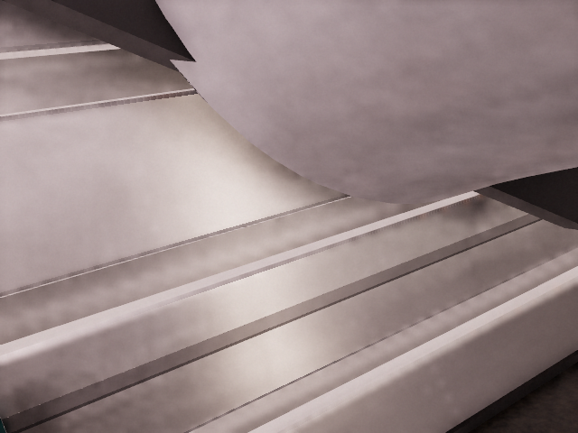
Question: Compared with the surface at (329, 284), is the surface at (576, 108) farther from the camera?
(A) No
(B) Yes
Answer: A

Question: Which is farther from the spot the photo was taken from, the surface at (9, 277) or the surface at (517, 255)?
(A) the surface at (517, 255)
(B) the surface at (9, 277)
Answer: A

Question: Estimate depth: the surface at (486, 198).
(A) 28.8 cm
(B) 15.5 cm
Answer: B

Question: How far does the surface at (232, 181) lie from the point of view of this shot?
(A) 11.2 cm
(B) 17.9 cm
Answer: A

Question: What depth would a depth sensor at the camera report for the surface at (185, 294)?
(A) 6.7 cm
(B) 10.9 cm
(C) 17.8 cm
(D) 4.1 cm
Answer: B

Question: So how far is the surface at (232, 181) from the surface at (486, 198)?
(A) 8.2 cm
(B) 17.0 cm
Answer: A

